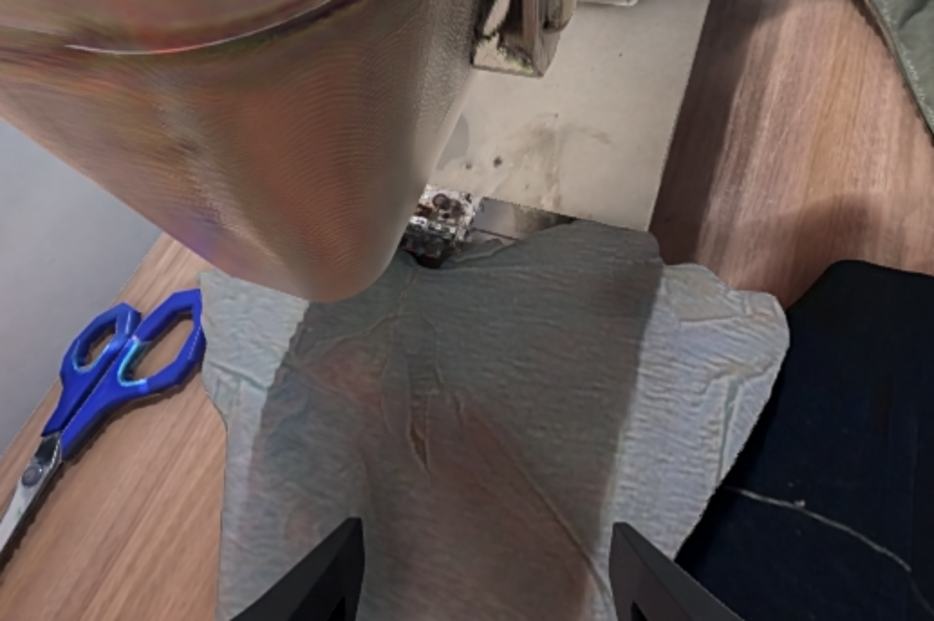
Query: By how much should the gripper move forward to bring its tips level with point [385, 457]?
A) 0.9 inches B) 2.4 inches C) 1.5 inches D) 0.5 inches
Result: B
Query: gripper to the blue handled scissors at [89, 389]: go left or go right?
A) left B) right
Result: A
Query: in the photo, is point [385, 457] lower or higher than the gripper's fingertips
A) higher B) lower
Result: A
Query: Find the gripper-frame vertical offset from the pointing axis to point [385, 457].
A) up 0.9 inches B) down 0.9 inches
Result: B
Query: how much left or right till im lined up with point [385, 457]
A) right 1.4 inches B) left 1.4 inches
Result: B
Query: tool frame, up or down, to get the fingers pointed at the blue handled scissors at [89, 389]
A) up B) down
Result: B
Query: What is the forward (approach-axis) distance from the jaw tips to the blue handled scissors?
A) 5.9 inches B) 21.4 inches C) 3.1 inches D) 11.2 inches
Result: A
